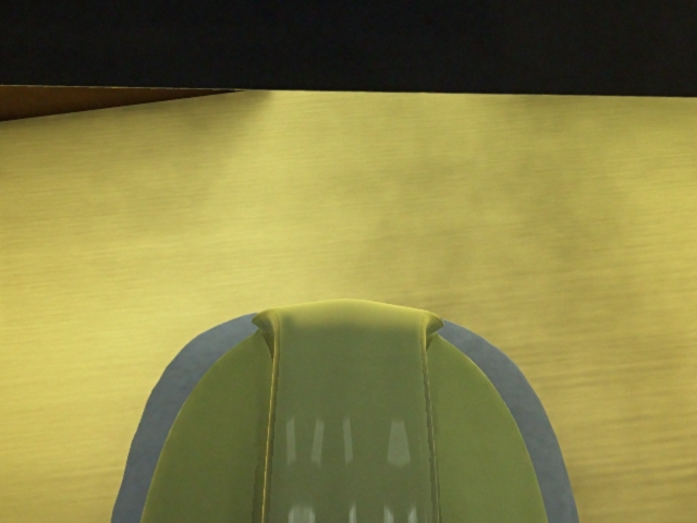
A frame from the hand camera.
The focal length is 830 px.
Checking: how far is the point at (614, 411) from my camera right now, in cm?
25.0 centimeters
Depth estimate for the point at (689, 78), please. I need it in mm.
126 millimeters
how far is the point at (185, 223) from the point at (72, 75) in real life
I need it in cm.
17.7 centimeters
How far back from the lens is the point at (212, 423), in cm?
14.1 centimeters
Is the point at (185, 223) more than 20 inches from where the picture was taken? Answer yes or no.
no
